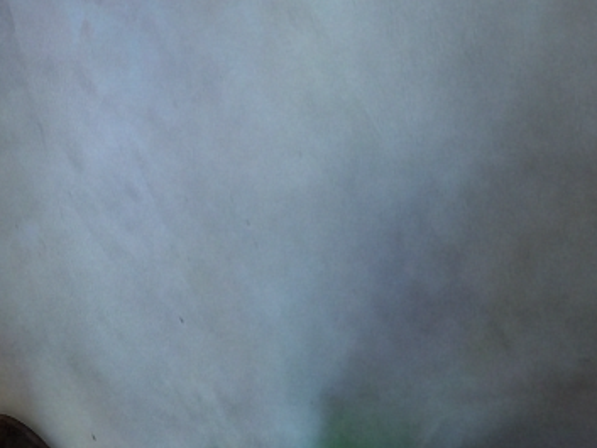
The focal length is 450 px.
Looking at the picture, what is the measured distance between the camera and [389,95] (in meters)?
0.110

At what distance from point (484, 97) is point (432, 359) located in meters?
0.069

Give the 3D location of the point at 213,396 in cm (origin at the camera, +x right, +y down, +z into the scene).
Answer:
(-3.1, 6.5, 17.1)

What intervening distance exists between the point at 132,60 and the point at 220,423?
13.1 cm

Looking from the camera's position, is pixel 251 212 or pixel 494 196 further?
pixel 251 212

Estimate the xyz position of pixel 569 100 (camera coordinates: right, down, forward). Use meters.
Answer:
(0.056, -0.026, 0.091)

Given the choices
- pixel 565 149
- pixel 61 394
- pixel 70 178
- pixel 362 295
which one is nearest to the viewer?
pixel 565 149

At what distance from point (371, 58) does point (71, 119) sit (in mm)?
114

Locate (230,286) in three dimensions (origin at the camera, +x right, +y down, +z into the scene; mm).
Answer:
(-22, 21, 152)

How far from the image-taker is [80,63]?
15.9 centimetres

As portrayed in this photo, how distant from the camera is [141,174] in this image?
15.9cm

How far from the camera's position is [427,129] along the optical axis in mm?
107

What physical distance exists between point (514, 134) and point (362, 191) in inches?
1.55

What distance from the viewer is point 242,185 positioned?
13.9 cm

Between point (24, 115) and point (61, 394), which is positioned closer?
point (24, 115)

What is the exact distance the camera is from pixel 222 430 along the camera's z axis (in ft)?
0.569

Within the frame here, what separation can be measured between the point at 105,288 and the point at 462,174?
0.476 feet

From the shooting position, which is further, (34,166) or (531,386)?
(34,166)

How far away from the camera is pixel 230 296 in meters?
0.153

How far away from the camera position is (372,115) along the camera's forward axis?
0.113 metres

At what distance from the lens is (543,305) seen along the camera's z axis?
0.339ft

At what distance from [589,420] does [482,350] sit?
0.095 ft

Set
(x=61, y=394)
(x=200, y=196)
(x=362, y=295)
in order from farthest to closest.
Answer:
(x=61, y=394)
(x=200, y=196)
(x=362, y=295)
